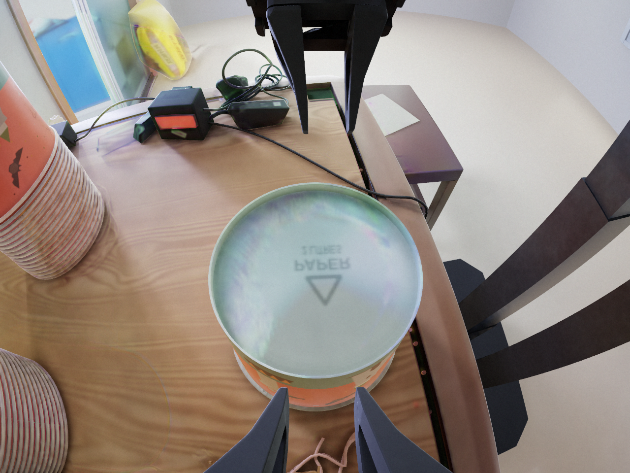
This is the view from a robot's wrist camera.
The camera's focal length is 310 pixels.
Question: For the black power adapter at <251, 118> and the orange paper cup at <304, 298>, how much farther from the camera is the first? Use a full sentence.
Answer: The additional distance from the camera to the black power adapter at <251, 118>, beyond the orange paper cup at <304, 298>, is 257 mm.

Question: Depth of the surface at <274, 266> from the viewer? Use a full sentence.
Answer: From the lens, the surface at <274, 266> is about 191 mm away.

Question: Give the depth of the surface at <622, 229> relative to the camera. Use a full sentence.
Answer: Along the camera's viewing axis, the surface at <622, 229> is 202 mm out.

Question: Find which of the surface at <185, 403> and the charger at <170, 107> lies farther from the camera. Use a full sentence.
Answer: Between the surface at <185, 403> and the charger at <170, 107>, the greater distance from the camera belongs to the charger at <170, 107>.

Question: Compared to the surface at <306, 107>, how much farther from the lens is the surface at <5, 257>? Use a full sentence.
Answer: The surface at <5, 257> sits deeper in the scene than the surface at <306, 107>, by 152 mm.

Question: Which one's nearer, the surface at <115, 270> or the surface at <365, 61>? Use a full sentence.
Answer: The surface at <115, 270> and the surface at <365, 61> differ in depth, and the closer of them is the surface at <365, 61>.

